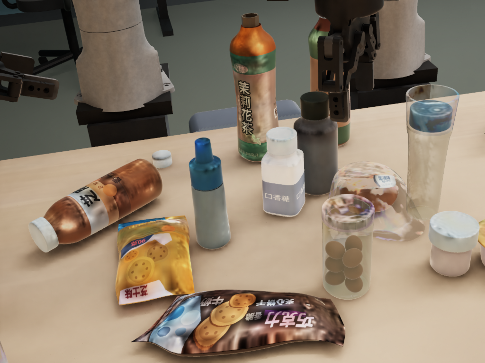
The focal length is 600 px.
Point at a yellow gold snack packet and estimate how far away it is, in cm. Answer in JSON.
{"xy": [153, 260], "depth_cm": 68.4}
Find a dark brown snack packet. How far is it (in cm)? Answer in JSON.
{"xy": [189, 336], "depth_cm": 58.8}
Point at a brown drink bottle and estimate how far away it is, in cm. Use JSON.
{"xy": [94, 216], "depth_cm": 75.7}
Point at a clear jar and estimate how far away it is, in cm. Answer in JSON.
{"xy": [343, 273], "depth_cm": 62.7}
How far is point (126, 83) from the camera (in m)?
1.062
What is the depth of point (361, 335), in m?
0.602
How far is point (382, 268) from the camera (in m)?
0.688
